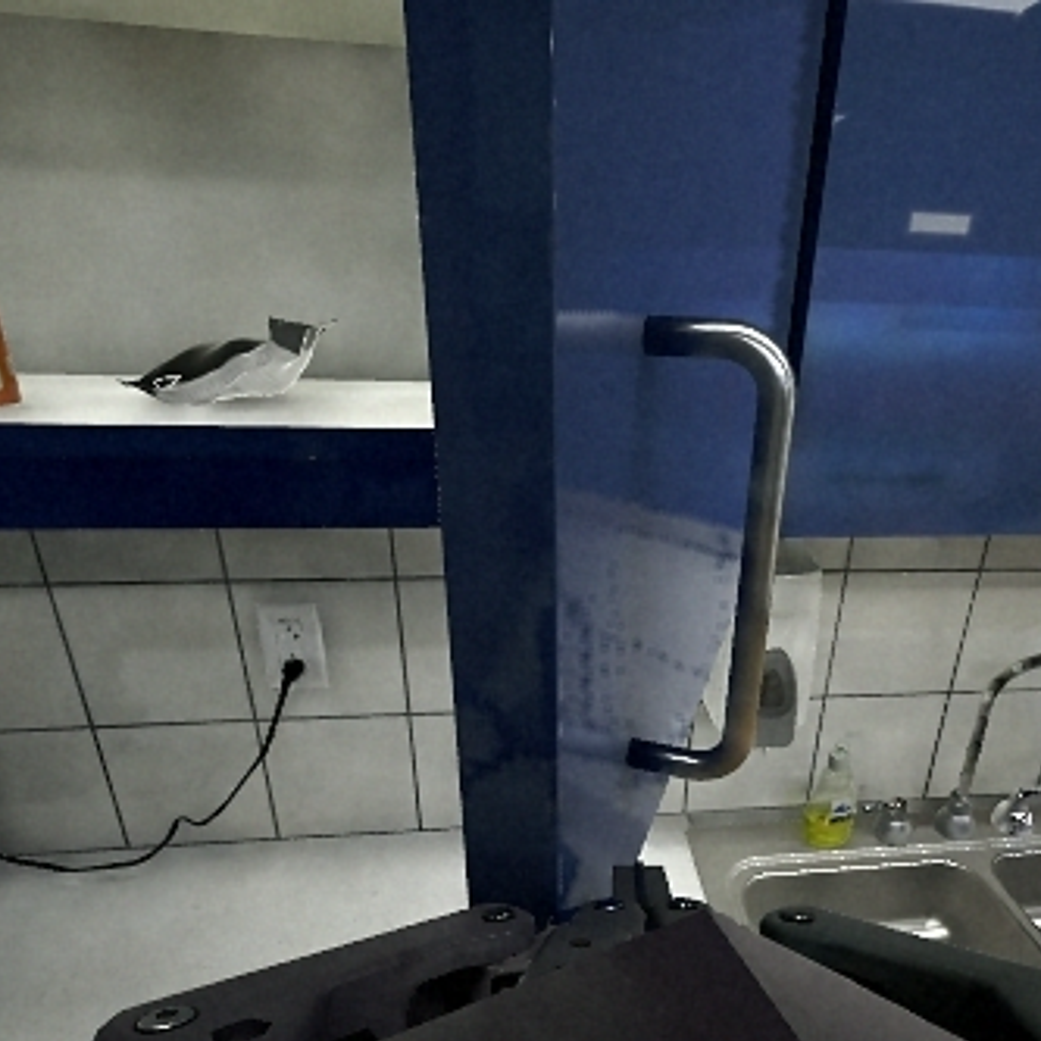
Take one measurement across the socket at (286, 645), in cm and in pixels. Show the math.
Real size ~ 7.4 cm
Edge pixels: (263, 649), (321, 641)
Apparent size = sqrt((321 - 263)**2 + (649 - 641)**2) = 59 px
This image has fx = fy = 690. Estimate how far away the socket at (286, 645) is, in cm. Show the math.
Depth = focal length * real size / apparent size = 690 * 7.4 / 59 = 86.5 cm
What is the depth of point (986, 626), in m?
1.021
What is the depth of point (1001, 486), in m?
0.528
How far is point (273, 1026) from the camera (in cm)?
7.5
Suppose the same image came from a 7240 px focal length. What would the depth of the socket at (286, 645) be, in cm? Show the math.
Depth = focal length * real size / apparent size = 7240 * 7.4 / 59 = 908.1 cm
